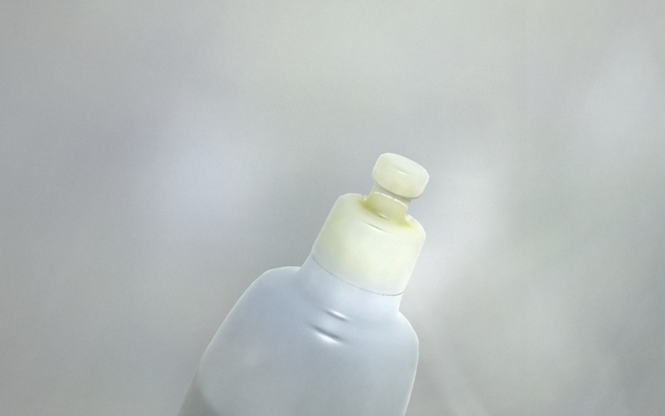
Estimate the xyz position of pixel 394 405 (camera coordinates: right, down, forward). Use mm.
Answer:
(17, 53, 519)

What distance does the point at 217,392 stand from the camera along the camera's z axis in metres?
0.517

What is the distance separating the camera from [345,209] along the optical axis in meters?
0.510

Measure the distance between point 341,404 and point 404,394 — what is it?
22 millimetres

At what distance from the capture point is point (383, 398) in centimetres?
51.4

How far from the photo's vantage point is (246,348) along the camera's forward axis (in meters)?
0.514

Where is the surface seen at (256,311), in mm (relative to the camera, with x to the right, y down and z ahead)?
(-20, 27, 515)

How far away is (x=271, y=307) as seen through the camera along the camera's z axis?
513 mm

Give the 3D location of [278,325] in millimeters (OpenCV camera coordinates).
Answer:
(-14, 31, 509)

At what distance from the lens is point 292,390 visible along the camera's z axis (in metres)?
0.507

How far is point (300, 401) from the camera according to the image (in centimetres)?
50.7

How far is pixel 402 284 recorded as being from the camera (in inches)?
20.33

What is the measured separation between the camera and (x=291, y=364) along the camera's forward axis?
0.507 metres

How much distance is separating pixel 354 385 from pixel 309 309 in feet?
0.076

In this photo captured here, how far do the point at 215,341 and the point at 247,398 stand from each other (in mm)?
23
